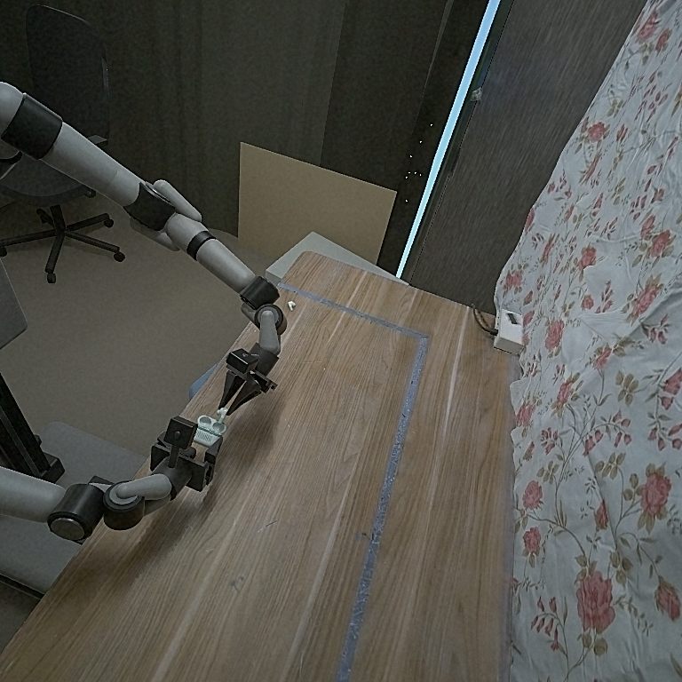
Operator: Say whether the spot at (x=69, y=190) sits closer to the lens than the white box @ (x=508, y=337) does.
A) No
B) Yes
Robot: A) No
Operator: I'm wondering how far the white box @ (x=508, y=337) is from the spot at (x=107, y=663).
A) 31.8 centimetres
B) 114.2 centimetres
C) 16.7 centimetres
D) 60.2 centimetres
Robot: B) 114.2 centimetres
Operator: From where the camera is, is the spot at (x=409, y=586) the more distant one compared to the spot at (x=434, y=456)?
A) Yes
B) No
Robot: B) No
Operator: Compute the depth difference, the spot at (x=309, y=277) minus the spot at (x=83, y=554).
A) 63.9 centimetres
B) 42.8 centimetres
Robot: A) 63.9 centimetres
Operator: In this photo, does the spot at (x=41, y=555) lie less than 58 centimetres from the point the shot was taken from?
A) No
B) Yes
Robot: A) No
Operator: For this image, is the spot at (x=107, y=663) less than 90 centimetres away from the camera?
A) No
B) Yes
Robot: B) Yes
Operator: Can you estimate how far the spot at (x=409, y=586) is from the spot at (x=69, y=190)?
A) 229.5 centimetres
B) 471.8 centimetres
C) 969.9 centimetres
D) 1994.1 centimetres
Robot: A) 229.5 centimetres
